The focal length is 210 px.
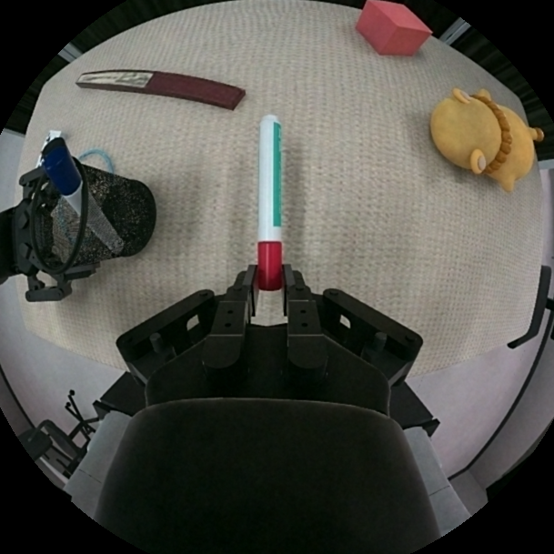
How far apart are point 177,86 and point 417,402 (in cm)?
65.4

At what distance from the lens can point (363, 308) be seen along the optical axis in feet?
0.32

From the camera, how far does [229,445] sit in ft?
0.07

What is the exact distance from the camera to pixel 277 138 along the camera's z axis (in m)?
0.13

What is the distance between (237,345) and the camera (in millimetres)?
65

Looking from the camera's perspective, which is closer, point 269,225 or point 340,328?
point 340,328

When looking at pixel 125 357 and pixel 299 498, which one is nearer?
pixel 299 498

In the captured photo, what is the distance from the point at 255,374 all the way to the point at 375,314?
6.1cm

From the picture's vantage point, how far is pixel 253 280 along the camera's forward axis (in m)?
0.13

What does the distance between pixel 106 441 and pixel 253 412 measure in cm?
39.9

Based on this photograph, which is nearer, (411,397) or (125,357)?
(125,357)

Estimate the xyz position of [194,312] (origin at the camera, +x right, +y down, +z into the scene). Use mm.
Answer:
(-40, 17, 98)

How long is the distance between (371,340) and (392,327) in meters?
0.01

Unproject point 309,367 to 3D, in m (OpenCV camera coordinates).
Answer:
(0.009, 0.025, 0.056)

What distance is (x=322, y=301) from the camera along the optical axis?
113 mm

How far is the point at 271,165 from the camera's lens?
0.443 ft

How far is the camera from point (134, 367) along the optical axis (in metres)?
0.07

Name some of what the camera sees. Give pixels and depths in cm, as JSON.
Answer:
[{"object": "yellow plush toy", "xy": [480, 149], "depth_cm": 12.3}, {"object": "black mesh pen cup", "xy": [133, 217], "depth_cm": 15.0}, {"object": "dark red strip", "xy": [180, 86], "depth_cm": 16.0}, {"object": "white marker", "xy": [273, 137], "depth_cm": 13.2}, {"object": "red cube", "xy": [379, 51], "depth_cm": 14.8}]
